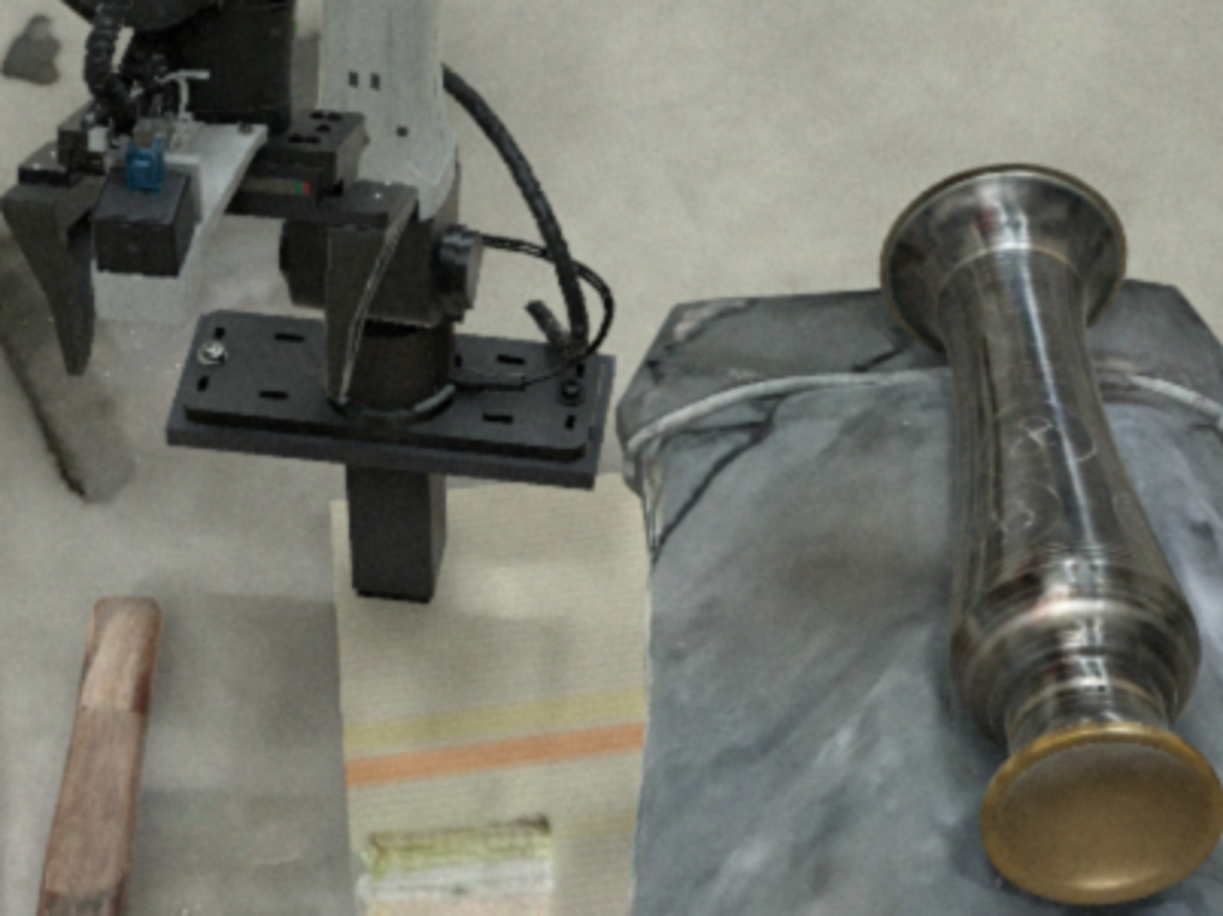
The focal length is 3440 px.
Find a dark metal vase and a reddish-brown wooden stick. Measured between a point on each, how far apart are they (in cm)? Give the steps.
Dark metal vase: at (1051, 693), depth ≈ 125.8 cm
Reddish-brown wooden stick: at (122, 626), depth ≈ 171.9 cm
Difference in the image plane ≈ 38.0 cm
Depth difference = 171.9 - 125.8 = 46.1 cm
Distance = sqrt(difference in the image plane^2 + depth difference^2) = sqrt(38.0^2 + 46.1^2) = 59.7 cm
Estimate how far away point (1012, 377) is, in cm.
139.9
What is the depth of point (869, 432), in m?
1.458
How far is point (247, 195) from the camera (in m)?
1.217
